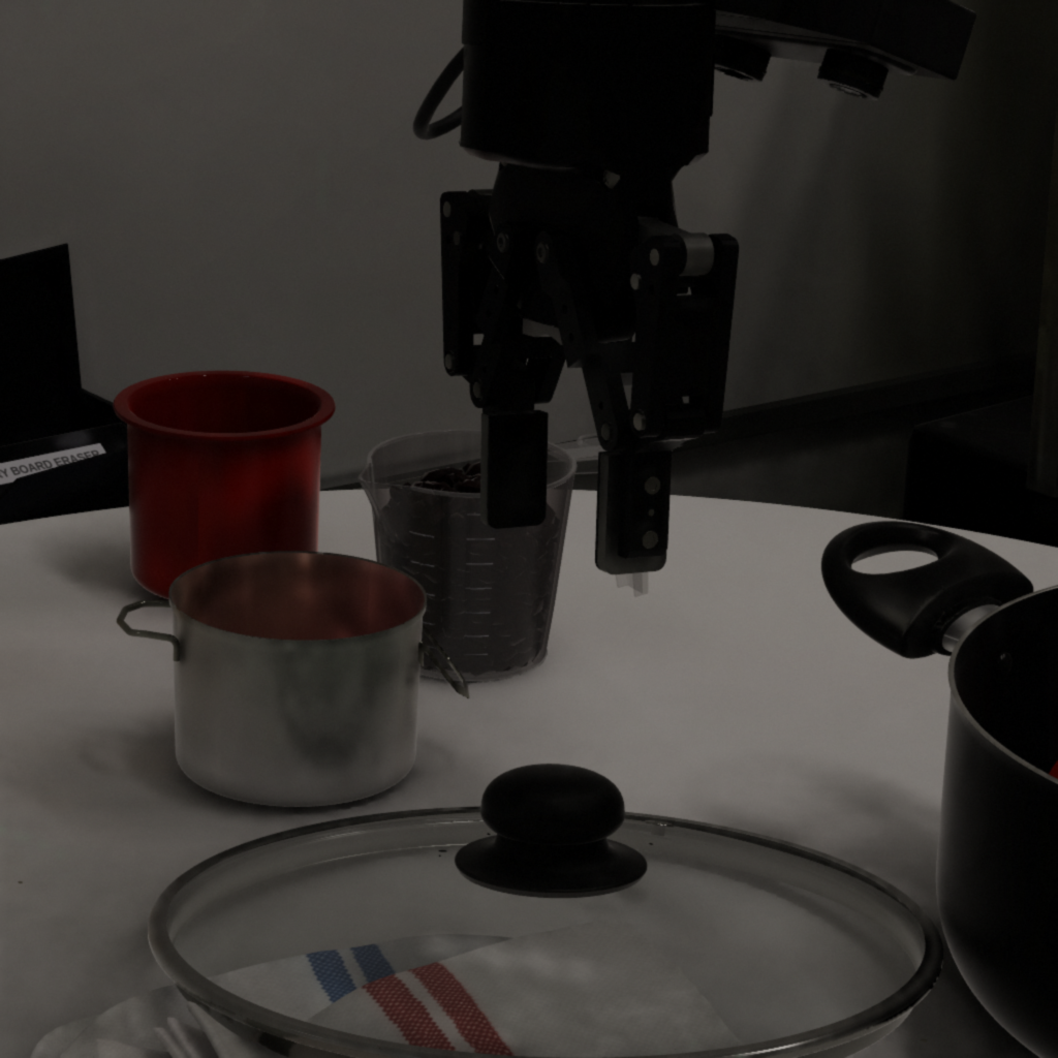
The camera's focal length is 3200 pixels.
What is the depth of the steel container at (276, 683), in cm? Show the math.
Physical size ≈ 9.9 cm
Edges: (174, 728), (422, 620)
Size in pixels = √((422 − 174)² + (728 − 620)²) = 270 px
Distance from the camera = focal length × physical size / size in pixels = 3200 × 9.9 / 270 = 117.3 cm
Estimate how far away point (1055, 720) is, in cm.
110.4
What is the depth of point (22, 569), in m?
1.36
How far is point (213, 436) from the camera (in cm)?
129.0
